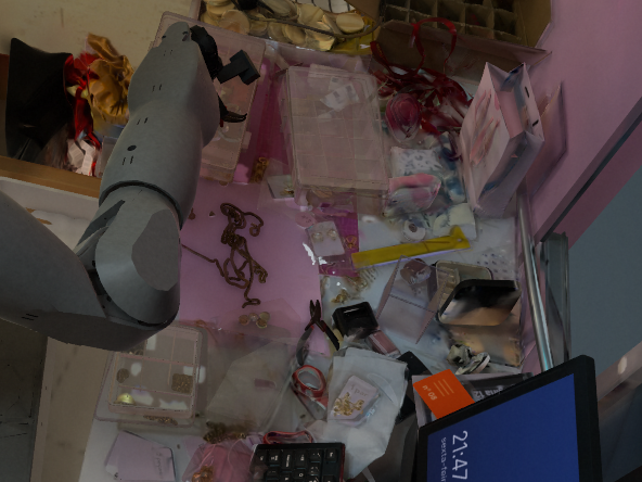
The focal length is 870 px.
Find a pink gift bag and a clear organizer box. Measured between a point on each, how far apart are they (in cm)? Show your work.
Pink gift bag: at (500, 166), depth ~ 138.0 cm
Clear organizer box: at (348, 135), depth ~ 143.0 cm
Offset in the image plane ~ 24.7 cm
Depth offset = 143.0 - 138.0 = 5.0 cm
Total distance = sqrt(offset in the image plane**2 + depth offset**2) = sqrt(24.7**2 + 5.0**2) = 25.2 cm
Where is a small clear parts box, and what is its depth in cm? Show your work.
Pixel: (141, 397)
Edges: (107, 369), (199, 379)
Size in pixels = sqrt((199 - 107)**2 + (379 - 369)**2) = 93 px
True size ~ 12.7 cm
Distance from the camera = focal length * true size / size in pixels = 870 * 12.7 / 93 = 118.8 cm
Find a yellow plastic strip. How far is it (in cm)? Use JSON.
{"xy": [420, 246], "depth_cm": 143.8}
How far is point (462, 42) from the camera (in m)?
1.526
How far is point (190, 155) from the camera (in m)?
0.996
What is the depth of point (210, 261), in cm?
134.3
